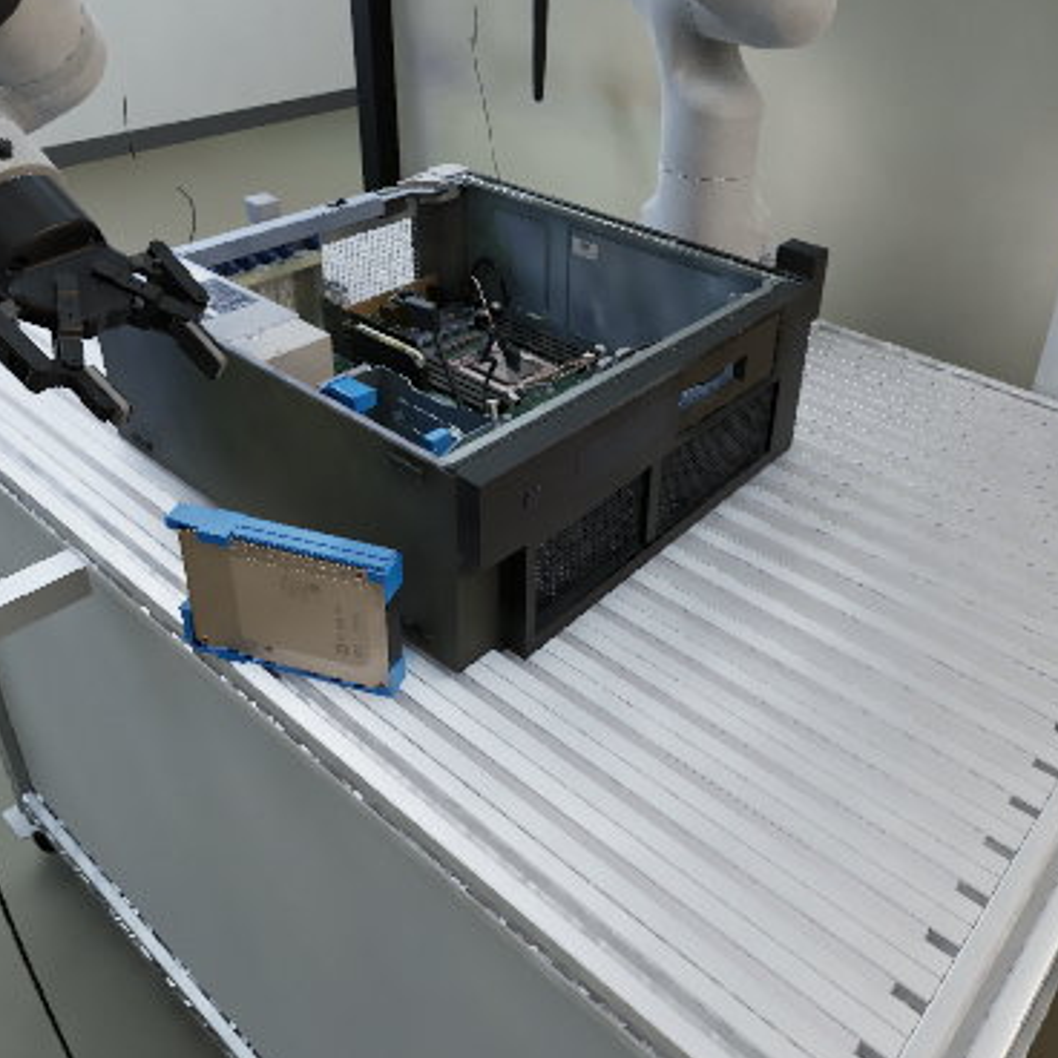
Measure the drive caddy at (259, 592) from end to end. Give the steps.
Actual span ≈ 15.1 cm
Edge pixels: (184, 575), (399, 625)
Span in the image = √((399 - 184)² + (625 - 575)²) = 221 px
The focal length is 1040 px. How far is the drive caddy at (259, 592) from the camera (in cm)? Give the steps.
Depth = focal length × actual span / span in the image = 1040 × 15.1 / 221 = 71.1 cm
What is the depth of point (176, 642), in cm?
77.7
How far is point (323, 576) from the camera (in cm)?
66.2
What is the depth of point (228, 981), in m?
1.110
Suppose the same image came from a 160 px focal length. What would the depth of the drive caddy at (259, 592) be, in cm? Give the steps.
Depth = focal length × actual span / span in the image = 160 × 15.1 / 221 = 10.9 cm
